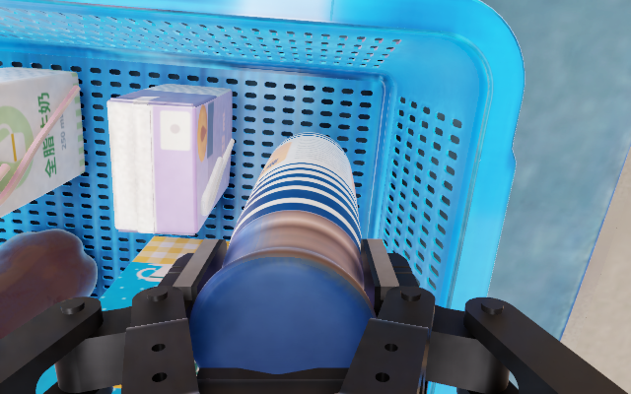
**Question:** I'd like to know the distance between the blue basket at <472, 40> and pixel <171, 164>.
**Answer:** Around 14.2 centimetres

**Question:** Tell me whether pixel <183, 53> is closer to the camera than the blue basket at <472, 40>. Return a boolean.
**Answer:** False

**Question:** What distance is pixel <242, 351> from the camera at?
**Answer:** Around 12.2 centimetres

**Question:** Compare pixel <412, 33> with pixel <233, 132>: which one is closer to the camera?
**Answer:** Pixel <412, 33>

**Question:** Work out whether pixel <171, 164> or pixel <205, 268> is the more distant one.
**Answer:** Pixel <171, 164>

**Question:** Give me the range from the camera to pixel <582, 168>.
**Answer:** Around 31.3 centimetres

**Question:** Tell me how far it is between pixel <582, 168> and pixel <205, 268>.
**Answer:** Around 27.6 centimetres

